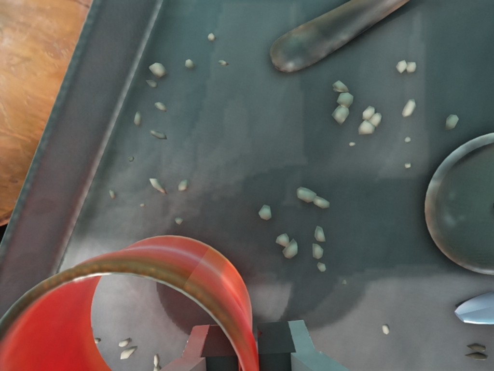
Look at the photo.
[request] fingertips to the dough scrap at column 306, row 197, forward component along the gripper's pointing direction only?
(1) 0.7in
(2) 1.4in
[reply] (2) 1.4in
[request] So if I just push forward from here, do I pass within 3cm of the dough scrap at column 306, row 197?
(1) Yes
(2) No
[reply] (2) No
